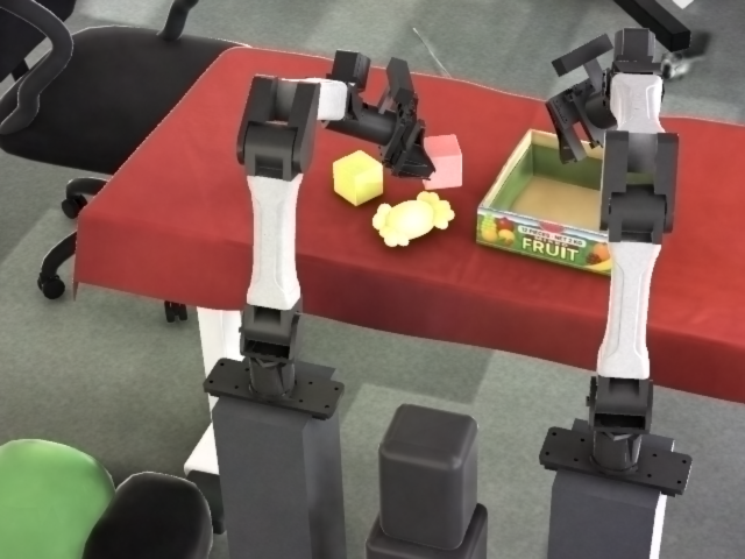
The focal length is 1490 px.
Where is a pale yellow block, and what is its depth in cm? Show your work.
Location: (348, 176)
Edge pixels: (348, 155), (368, 200)
Span in the image = sqrt((368 - 348)^2 + (200 - 155)^2) = 49 px
Real span ≈ 8.3 cm
Distance from the camera = focal length * real span / span in the image = 1490 * 8.3 / 49 = 252.4 cm
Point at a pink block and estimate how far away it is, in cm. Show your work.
Location: (446, 144)
Edge pixels: (442, 136), (442, 188)
Span in the image = 188 - 136 = 52 px
Real span ≈ 8.3 cm
Distance from the camera = focal length * real span / span in the image = 1490 * 8.3 / 52 = 237.8 cm
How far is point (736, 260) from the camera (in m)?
2.372
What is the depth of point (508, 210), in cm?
248.2
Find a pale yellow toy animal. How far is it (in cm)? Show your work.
Location: (397, 231)
Edge pixels: (379, 231), (445, 201)
Span in the image = sqrt((445 - 379)^2 + (231 - 201)^2) = 72 px
Real span ≈ 12.3 cm
Distance from the camera = focal length * real span / span in the image = 1490 * 12.3 / 72 = 254.5 cm
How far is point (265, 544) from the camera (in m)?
2.284
